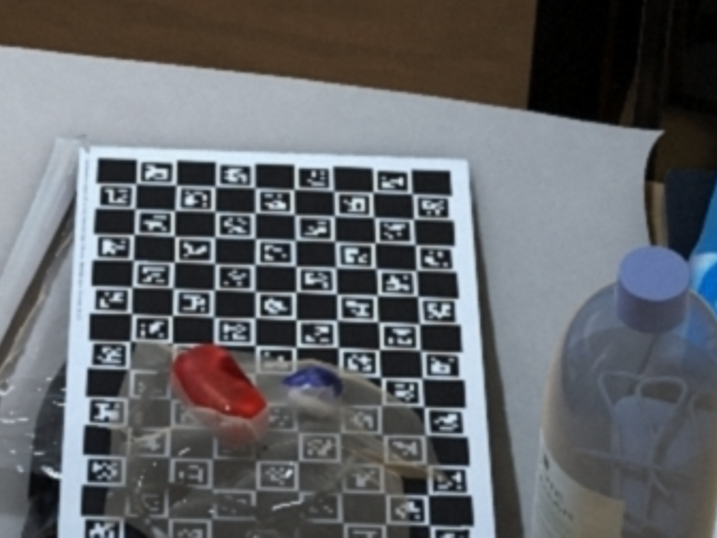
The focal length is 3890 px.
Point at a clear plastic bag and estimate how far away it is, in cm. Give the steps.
Location: (336, 468)
Opposite edges: (111, 434), (439, 464)
Size in pixels = √((439 - 111)² + (464 - 434)²) = 329 px
Physical size ≈ 15.2 cm
Depth = focal length · physical size / size in pixels = 3890 · 15.2 / 329 = 179.7 cm
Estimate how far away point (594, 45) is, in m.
2.967
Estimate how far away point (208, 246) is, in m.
1.921
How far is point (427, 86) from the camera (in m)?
3.106
